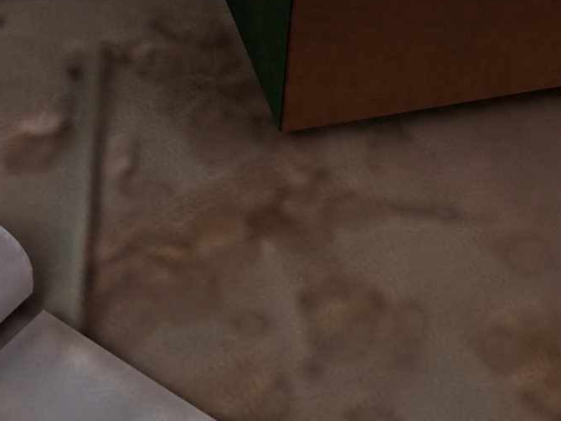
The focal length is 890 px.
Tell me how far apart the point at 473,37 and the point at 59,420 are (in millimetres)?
216

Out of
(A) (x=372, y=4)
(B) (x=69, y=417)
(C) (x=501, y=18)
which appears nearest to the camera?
(B) (x=69, y=417)

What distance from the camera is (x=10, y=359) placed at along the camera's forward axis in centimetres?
28.9

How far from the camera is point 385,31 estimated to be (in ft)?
1.124

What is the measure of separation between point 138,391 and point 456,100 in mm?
188

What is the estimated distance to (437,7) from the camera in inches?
13.48

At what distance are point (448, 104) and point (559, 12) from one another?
0.192 feet

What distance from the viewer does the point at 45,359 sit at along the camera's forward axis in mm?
290

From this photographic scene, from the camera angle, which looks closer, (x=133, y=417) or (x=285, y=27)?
(x=133, y=417)

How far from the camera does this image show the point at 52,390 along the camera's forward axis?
283 millimetres

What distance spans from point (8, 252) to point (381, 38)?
0.525ft

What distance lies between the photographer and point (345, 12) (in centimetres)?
33.0

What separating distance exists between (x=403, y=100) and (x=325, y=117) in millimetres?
35

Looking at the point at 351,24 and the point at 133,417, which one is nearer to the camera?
the point at 133,417

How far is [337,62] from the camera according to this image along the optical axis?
34.7 cm

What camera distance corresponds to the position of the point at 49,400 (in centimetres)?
28.1

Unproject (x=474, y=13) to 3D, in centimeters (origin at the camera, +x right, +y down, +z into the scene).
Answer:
(7.6, -7.7, 35.0)

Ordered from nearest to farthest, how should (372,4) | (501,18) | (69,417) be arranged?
(69,417) → (372,4) → (501,18)

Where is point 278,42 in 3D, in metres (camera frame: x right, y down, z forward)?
(-0.001, -0.065, 0.345)

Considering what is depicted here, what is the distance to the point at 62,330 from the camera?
0.298 metres

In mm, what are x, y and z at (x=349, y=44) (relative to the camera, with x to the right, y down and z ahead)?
(26, -63, 342)

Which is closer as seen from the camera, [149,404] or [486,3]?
[149,404]

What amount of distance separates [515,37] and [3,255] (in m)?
0.220
